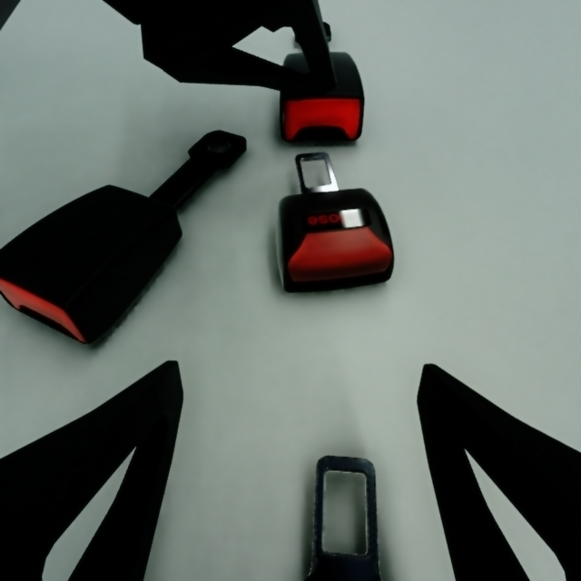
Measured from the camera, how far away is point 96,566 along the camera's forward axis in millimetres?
87

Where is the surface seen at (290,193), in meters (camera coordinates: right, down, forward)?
(0.000, -0.055, 0.237)

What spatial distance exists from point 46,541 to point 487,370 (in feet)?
0.534

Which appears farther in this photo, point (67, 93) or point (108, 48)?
point (108, 48)

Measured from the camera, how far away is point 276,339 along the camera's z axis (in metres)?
0.184

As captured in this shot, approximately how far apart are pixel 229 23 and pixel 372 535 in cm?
17.5

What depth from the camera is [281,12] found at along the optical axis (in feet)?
0.468

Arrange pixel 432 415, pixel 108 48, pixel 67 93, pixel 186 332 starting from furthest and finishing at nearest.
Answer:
pixel 108 48 > pixel 67 93 > pixel 186 332 > pixel 432 415

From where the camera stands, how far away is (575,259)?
0.205 meters

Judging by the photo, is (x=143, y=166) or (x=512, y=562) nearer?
(x=512, y=562)

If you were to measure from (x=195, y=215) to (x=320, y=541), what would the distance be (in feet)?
0.549

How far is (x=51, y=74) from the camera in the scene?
319mm

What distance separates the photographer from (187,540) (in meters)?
0.141

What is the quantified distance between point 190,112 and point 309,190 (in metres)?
0.126

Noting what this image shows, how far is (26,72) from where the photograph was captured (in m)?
0.322

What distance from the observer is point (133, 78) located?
313mm

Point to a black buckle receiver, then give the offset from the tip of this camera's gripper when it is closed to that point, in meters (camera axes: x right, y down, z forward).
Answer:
(89,248), offset (-0.086, -0.042, 0.056)

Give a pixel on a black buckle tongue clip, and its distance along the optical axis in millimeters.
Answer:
(322, 234), 178 millimeters

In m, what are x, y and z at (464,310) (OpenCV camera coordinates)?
(0.079, 0.009, 0.190)
